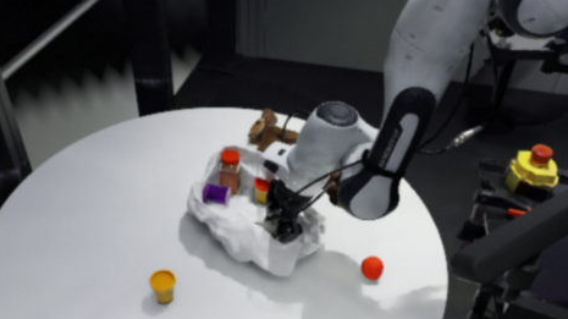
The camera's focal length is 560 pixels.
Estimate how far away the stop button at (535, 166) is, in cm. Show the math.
True span ≈ 11.2 cm
Edges: (522, 196), (545, 145)
Span in the image = √((545 − 522)² + (196 − 145)²) = 56 px
Distance from the camera = focal length × true span / span in the image = 560 × 11.2 / 56 = 112.0 cm
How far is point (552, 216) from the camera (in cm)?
56.5
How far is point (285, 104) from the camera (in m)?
2.947
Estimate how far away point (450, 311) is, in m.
1.923
